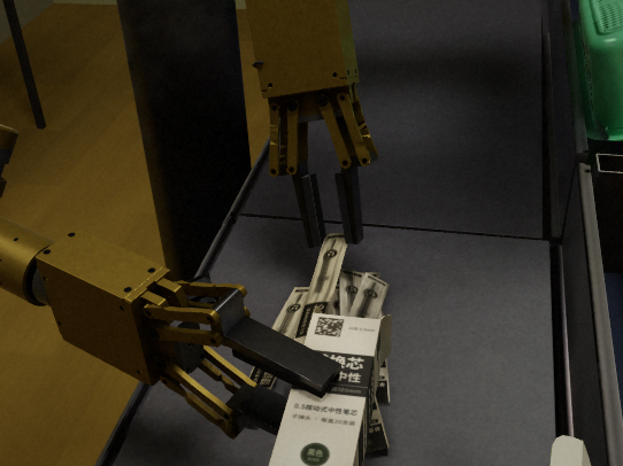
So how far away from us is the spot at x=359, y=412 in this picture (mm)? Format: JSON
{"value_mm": 461}
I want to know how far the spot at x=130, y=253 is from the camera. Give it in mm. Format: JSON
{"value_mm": 561}
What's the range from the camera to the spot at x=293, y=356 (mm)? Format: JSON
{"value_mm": 481}
